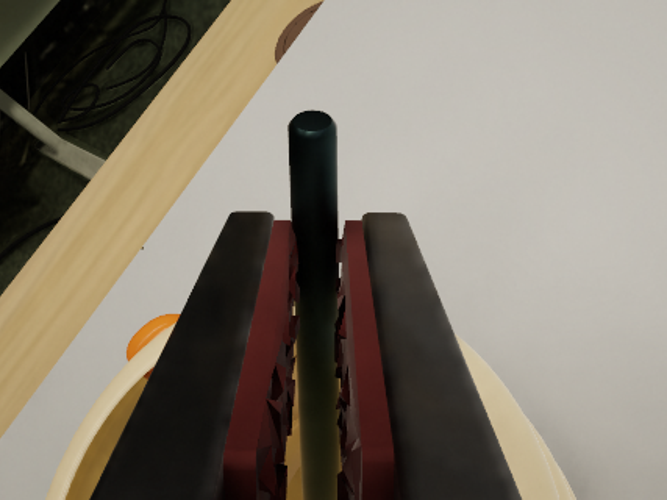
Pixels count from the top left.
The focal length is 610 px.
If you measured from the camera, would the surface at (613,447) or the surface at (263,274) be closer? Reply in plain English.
The surface at (263,274) sits closer.
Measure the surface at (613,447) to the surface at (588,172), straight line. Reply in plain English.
approx 93 mm
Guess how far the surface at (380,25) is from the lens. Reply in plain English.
291 mm, roughly.
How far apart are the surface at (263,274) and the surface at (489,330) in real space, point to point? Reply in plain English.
Straight line: 155 mm.
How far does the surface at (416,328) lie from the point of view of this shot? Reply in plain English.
Around 49 mm.
